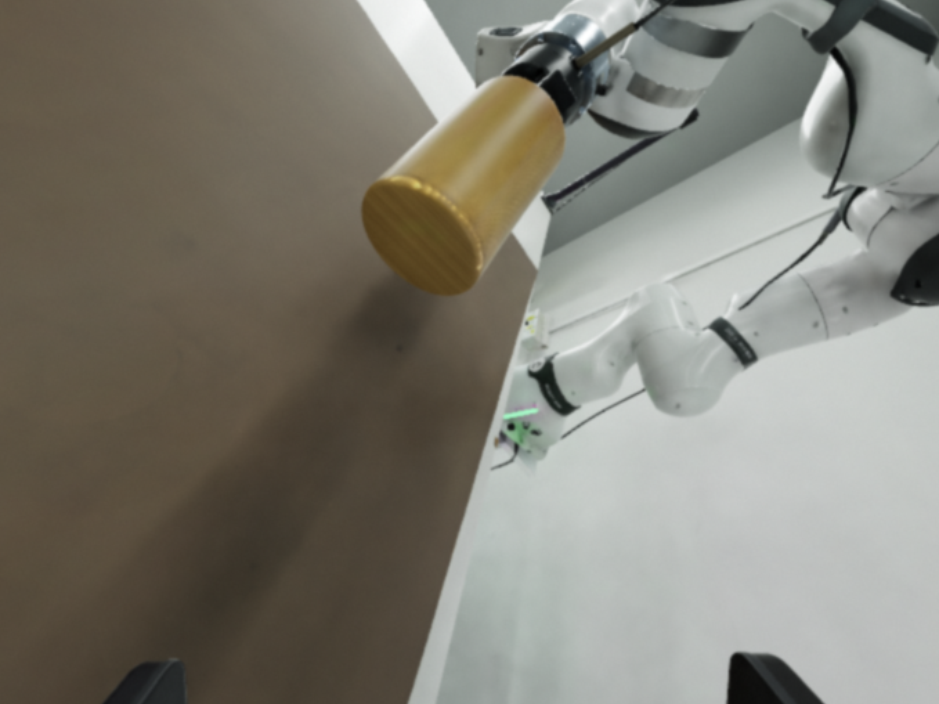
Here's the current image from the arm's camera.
The left-right offset of the brown bamboo cup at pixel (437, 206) with respect to the end effector is 0.6 centimeters left.
The spot at pixel (136, 516) sits 29.4 centimeters from the gripper's fingertips.
In the gripper frame, the vertical correction needed to align with the brown bamboo cup is 11.1 centimeters up.
